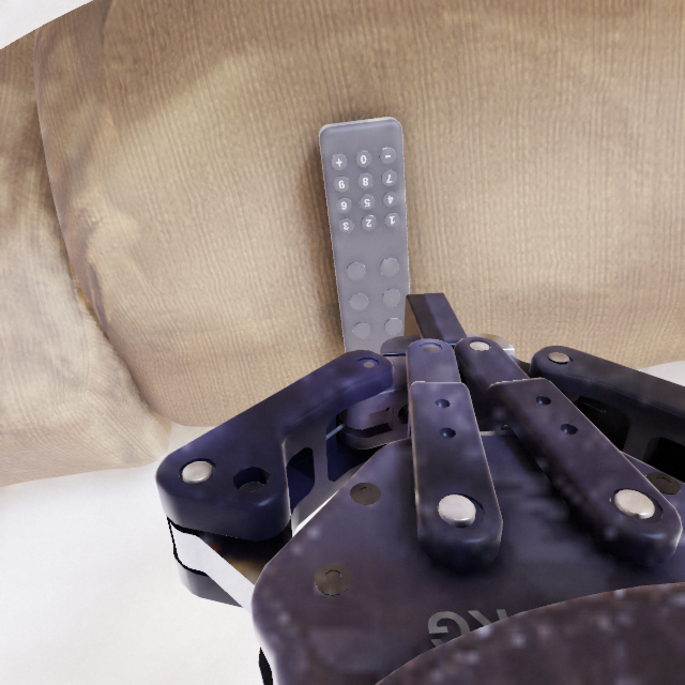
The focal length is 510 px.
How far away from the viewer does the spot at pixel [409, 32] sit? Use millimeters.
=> 268 mm
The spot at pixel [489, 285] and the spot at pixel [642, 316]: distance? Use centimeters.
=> 10.6 cm
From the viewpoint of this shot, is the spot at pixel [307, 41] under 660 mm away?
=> yes
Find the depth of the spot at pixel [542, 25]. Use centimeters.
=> 27.0 cm
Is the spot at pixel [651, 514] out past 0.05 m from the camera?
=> yes
